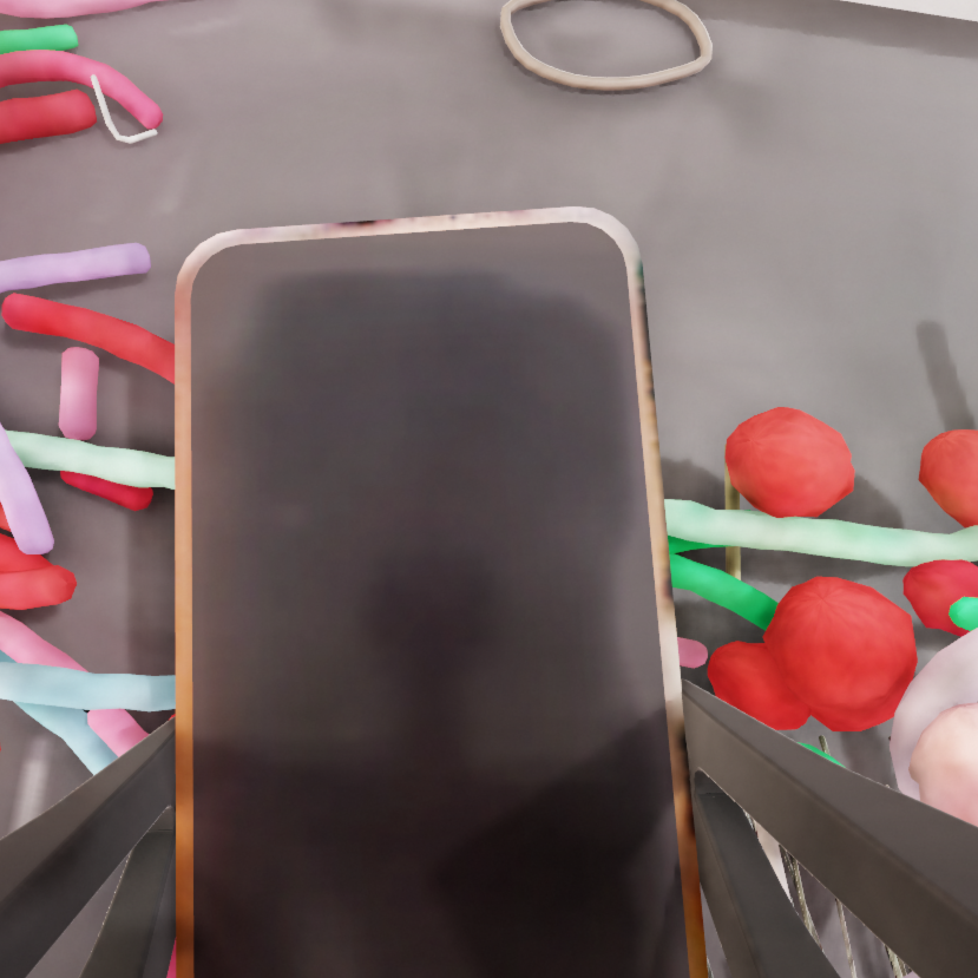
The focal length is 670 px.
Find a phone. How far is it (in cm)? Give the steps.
Location: (369, 566)
Edges: (176, 668), (679, 667)
Size in pixels = sqrt((679 - 176)^2 + (668 - 667)^2) = 503 px
True size: about 8.0 cm
Distance from the camera = focal length * true size / size in pixels = 670 * 8.0 / 503 = 10.7 cm
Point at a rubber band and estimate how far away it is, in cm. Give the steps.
Location: (696, 27)
Edges: (502, 35), (708, 35)
Size in pixels = 708 - 502 = 206 px
True size: about 5.3 cm
Distance from the camera = focal length * true size / size in pixels = 670 * 5.3 / 206 = 17.2 cm
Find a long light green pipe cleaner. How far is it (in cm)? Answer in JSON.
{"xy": [840, 536], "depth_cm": 12.7}
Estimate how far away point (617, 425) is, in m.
0.110
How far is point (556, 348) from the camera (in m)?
0.112
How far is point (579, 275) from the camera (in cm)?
11.3
